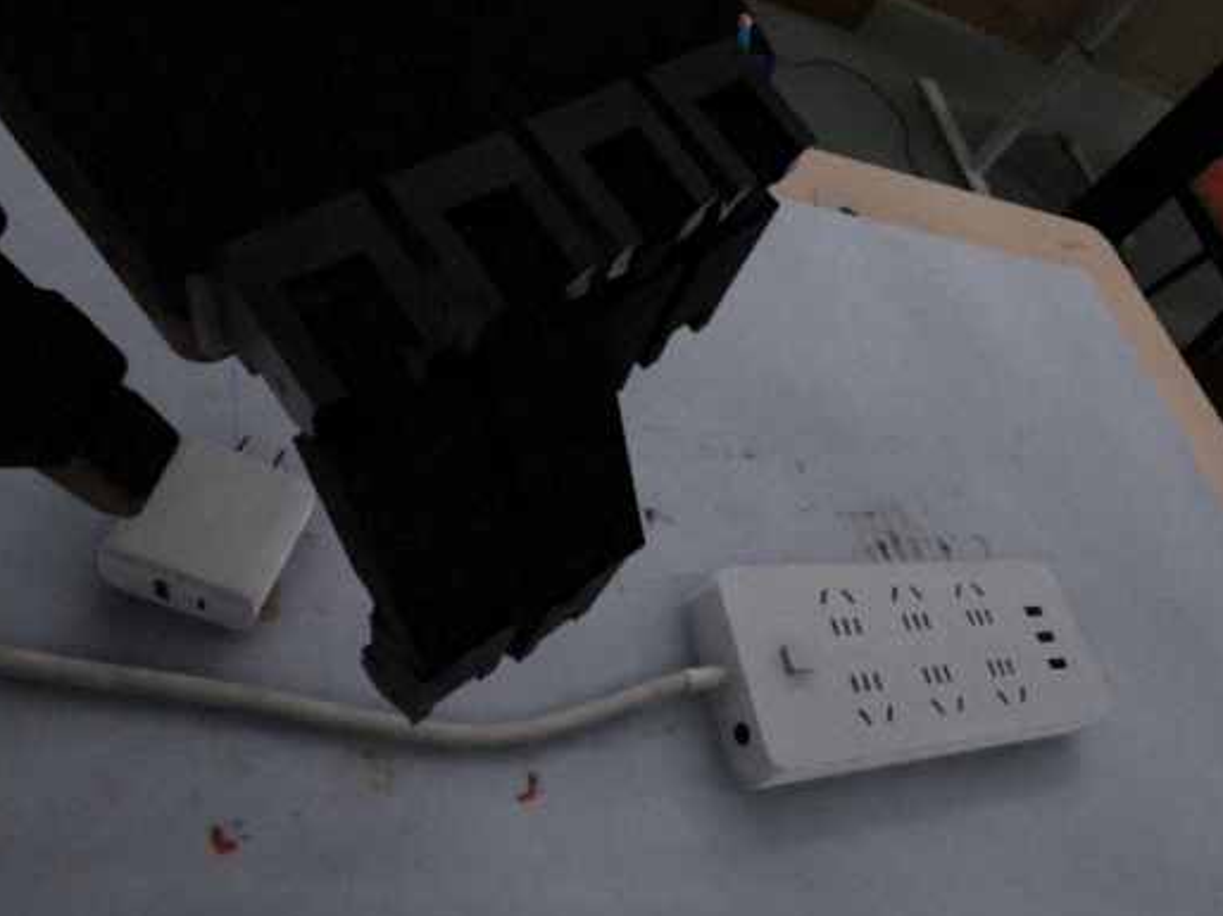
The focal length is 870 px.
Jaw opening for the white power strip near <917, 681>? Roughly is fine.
9 cm
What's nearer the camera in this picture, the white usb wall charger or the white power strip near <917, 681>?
the white usb wall charger
